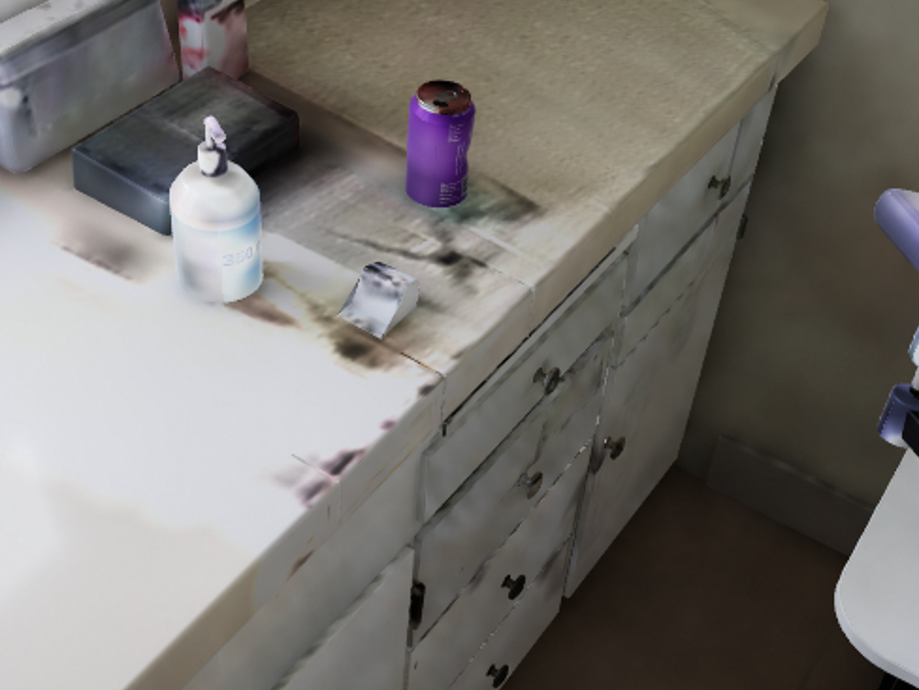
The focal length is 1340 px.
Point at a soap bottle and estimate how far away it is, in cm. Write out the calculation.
Pixel: (200, 246)
Opposite edges: (171, 212), (259, 207)
Apparent size = sqrt((259 - 171)**2 + (212 - 207)**2) = 88 px
Actual size ~ 7.6 cm
Distance = focal length * actual size / apparent size = 1340 * 7.6 / 88 = 115.7 cm
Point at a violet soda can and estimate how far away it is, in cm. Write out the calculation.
Pixel: (447, 123)
Opposite edges: (437, 206), (444, 81)
Apparent size = sqrt((444 - 437)**2 + (206 - 81)**2) = 125 px
Actual size ~ 12.5 cm
Distance = focal length * actual size / apparent size = 1340 * 12.5 / 125 = 134.0 cm
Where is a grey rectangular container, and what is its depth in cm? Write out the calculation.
Pixel: (44, 93)
Opposite edges: (38, 5), (99, 127)
Apparent size = sqrt((99 - 38)**2 + (127 - 5)**2) = 136 px
Actual size ~ 14.0 cm
Distance = focal length * actual size / apparent size = 1340 * 14.0 / 136 = 137.9 cm
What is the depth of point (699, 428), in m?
2.383
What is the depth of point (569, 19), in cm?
167.6
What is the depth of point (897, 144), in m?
1.868
